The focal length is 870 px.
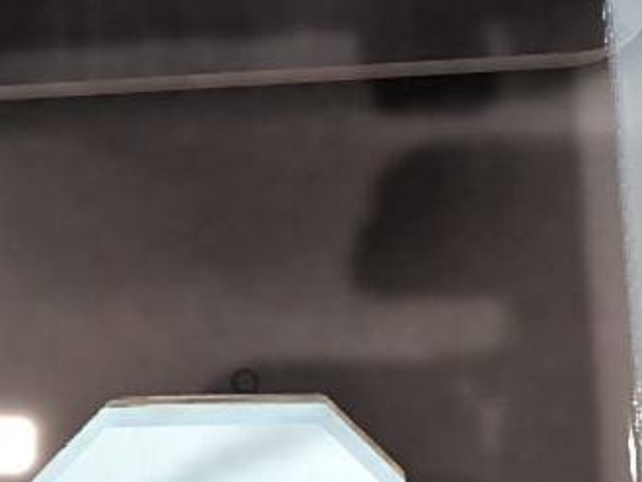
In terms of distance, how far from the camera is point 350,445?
0.093 m

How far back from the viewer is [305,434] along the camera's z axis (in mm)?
92

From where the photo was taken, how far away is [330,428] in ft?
0.306

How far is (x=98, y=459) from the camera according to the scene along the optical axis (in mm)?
91
